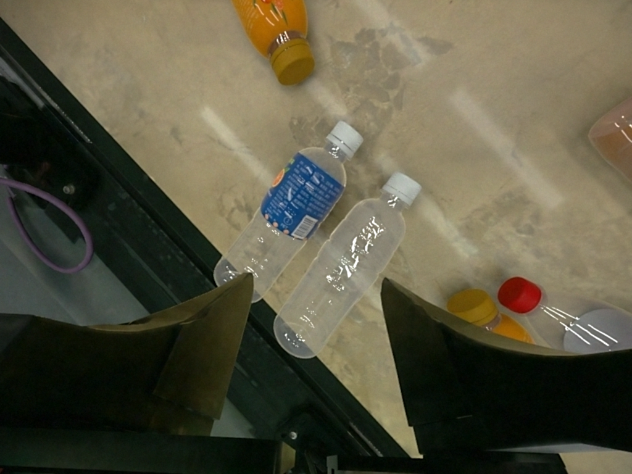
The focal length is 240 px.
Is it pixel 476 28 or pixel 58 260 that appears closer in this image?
pixel 476 28

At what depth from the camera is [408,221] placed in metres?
0.265

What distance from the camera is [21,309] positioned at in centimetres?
41.0

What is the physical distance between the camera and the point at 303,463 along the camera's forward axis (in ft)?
1.061

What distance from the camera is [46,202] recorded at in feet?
1.233

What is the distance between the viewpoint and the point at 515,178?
237mm

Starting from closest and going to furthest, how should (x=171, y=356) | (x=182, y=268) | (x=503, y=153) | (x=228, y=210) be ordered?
(x=171, y=356)
(x=503, y=153)
(x=228, y=210)
(x=182, y=268)

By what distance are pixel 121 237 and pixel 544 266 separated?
0.518 m

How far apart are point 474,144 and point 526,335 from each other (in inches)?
7.20

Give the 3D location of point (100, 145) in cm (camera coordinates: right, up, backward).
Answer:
(-30.7, 13.1, -34.5)

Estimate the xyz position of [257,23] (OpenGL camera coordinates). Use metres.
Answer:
(-0.050, 0.184, -0.209)

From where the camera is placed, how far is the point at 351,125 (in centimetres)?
26.0

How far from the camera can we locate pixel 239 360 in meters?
0.339

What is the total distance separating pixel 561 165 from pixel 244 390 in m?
0.453

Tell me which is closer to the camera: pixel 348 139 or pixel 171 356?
pixel 171 356

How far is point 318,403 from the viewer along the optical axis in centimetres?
32.4

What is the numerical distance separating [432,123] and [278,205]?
176 millimetres
